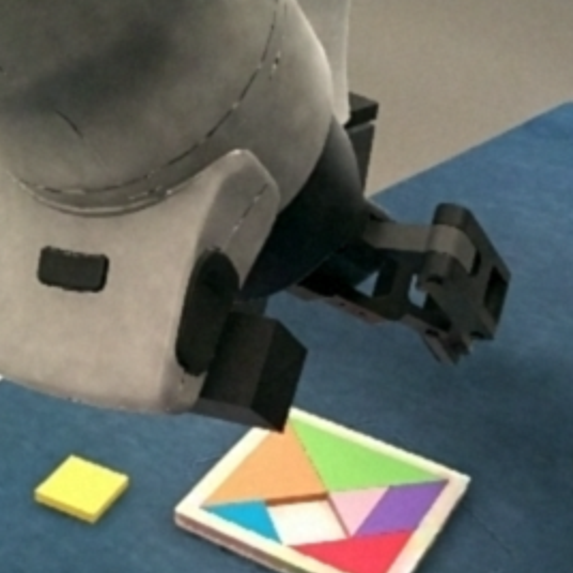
**the small yellow square tile at (80,486) how wide
Tell me briefly.**
About 3.6cm across.

